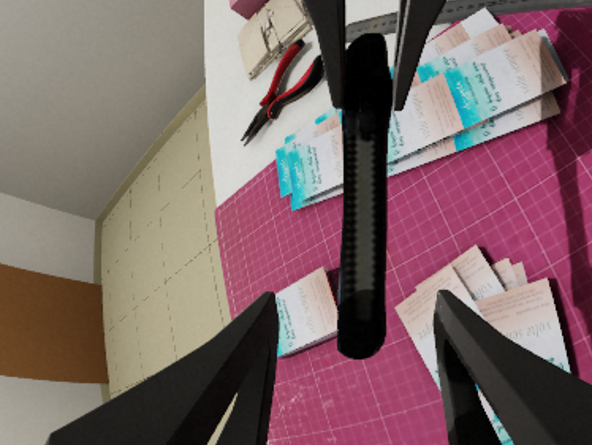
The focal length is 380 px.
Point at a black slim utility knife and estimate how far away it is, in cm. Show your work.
Location: (363, 110)
Opposite edges: (343, 195), (387, 196)
Apparent size = √((387 - 343)² + (196 - 195)²) = 44 px
Actual size ≈ 1.5 cm
Depth = focal length × actual size / apparent size = 380 × 1.5 / 44 = 13.0 cm
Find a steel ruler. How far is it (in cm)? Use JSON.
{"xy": [559, 0], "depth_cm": 24.3}
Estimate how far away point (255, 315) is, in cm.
8.6
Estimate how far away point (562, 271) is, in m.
0.200
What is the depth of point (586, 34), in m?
0.226
